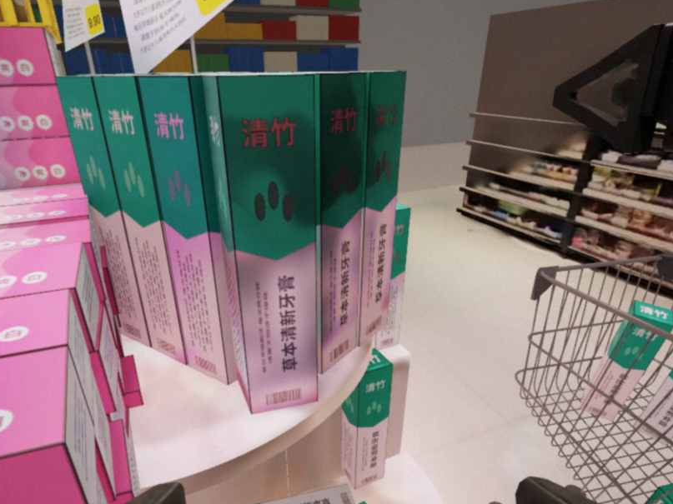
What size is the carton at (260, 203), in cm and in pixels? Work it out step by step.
Actual size ≈ 21.8 cm
Opposite edges: (258, 74), (264, 412)
Size in the image = sqrt((264 - 258)^2 + (412 - 74)^2) = 338 px
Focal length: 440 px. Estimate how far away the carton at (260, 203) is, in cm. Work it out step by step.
Distance from the camera = focal length * actual size / size in the image = 440 * 21.8 / 338 = 28.4 cm
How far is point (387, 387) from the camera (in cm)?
62.1
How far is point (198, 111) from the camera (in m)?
0.263
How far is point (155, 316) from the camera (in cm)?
37.7
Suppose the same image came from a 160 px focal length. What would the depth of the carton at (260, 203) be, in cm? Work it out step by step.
Distance from the camera = focal length * actual size / size in the image = 160 * 21.8 / 338 = 10.3 cm
